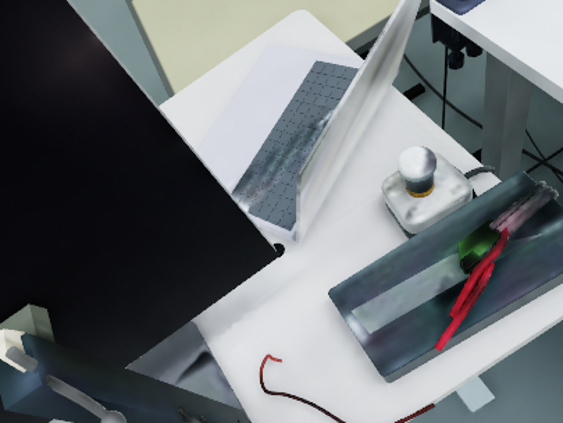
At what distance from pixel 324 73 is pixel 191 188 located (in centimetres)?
44.8

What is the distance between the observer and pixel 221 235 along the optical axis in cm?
36.8

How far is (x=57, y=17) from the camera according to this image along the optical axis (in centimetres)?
18.7

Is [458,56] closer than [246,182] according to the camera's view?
No

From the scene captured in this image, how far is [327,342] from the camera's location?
0.537 metres

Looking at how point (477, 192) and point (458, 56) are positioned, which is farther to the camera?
point (458, 56)

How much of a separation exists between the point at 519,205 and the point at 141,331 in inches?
14.71

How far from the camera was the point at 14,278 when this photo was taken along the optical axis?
0.279 meters

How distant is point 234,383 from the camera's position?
1.796ft

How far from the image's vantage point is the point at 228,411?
476 mm

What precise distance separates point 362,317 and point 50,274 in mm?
306

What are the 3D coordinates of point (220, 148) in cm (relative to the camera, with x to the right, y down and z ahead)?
(-8.8, -9.1, 69.7)

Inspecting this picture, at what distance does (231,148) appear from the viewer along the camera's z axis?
69.0cm

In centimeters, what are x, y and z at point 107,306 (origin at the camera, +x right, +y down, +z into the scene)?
(-12.9, 7.1, 35.4)

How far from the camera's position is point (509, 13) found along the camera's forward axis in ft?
2.049

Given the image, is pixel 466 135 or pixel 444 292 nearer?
pixel 444 292

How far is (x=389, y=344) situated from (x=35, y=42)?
0.399m
